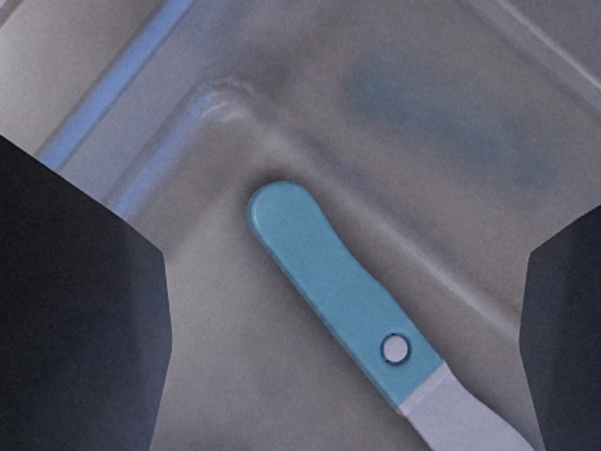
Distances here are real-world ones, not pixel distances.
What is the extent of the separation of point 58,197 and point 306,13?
3.86 inches

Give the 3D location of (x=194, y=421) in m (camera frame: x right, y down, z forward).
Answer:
(-0.021, 0.039, 0.193)

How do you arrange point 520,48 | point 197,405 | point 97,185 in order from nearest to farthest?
point 520,48
point 97,185
point 197,405

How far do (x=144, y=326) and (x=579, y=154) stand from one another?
0.259ft

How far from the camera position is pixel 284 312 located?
7.82 inches

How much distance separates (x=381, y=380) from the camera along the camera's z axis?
196 millimetres

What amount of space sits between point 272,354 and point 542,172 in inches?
2.85

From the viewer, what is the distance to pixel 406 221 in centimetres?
20.3

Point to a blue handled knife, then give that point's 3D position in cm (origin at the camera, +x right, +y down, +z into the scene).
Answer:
(308, 246), at (0.2, 0.4, 19.4)

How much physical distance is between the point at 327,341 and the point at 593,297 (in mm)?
131

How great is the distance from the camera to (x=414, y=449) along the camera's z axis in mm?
204

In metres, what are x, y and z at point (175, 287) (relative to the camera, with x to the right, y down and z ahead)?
(-0.025, 0.012, 0.193)

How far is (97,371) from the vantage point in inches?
2.81

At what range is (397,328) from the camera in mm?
197

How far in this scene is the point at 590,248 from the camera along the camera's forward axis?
7.2 cm

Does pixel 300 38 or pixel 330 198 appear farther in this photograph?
pixel 330 198

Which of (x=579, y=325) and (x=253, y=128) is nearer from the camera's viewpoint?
(x=579, y=325)

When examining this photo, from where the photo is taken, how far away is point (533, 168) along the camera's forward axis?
5.99 inches
